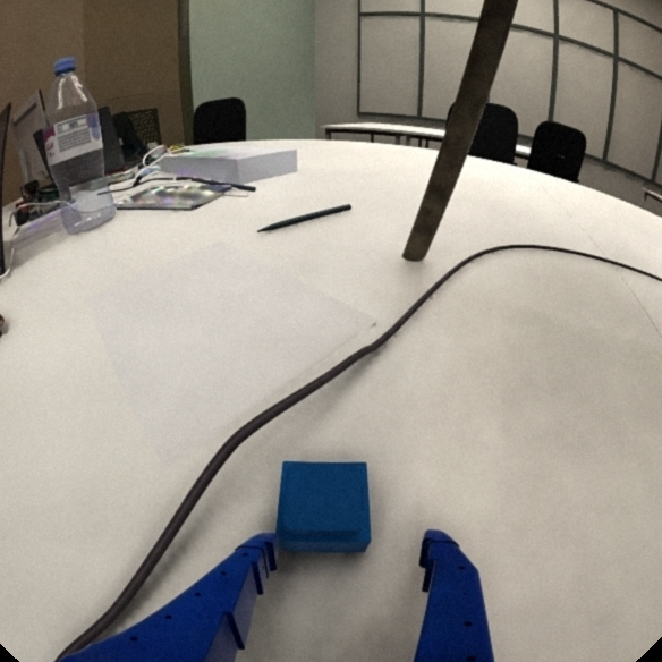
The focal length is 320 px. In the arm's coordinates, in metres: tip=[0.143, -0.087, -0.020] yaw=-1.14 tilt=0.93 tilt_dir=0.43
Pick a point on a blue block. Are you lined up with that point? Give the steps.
Blue block: at (307, 512)
Spot straight below the gripper: (322, 553)
Gap right in the image ~ -0.004 m
Gap up in the image ~ 0.010 m
Image right, in the arm's axes = (cos(yaw), sin(yaw)) = (cos(-1.14), sin(-1.14)) = (0.418, -0.909)
Image up, in the arm's axes = (-sin(yaw), cos(yaw)) = (0.909, 0.418)
Move = gap right * image right + gap up * image up = -0.004 * (0.418, -0.909) + 0.010 * (0.909, 0.418) = (0.007, 0.008) m
Goal = tip + move = (0.143, -0.087) + (0.007, 0.008) = (0.150, -0.079) m
Distance to move = sqrt(0.007**2 + 0.008**2) = 0.011 m
Lined up (within 0.02 m)? 0.011 < 0.02, so yes
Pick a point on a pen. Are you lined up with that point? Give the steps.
Pen: at (291, 221)
Spot straight below the gripper: (322, 553)
Gap right in the image ~ -0.040 m
Gap up in the image ~ 0.330 m
Image right, in the arm's axes = (cos(yaw), sin(yaw)) = (cos(-1.14), sin(-1.14)) = (0.418, -0.909)
Image up, in the arm's axes = (-sin(yaw), cos(yaw)) = (0.909, 0.418)
Move = gap right * image right + gap up * image up = -0.040 * (0.418, -0.909) + 0.330 * (0.909, 0.418) = (0.283, 0.174) m
Goal = tip + move = (0.143, -0.087) + (0.283, 0.174) = (0.426, 0.087) m
Distance to move = sqrt(0.283**2 + 0.174**2) = 0.332 m
Lined up (within 0.02 m)? 0.332 >= 0.02, so no
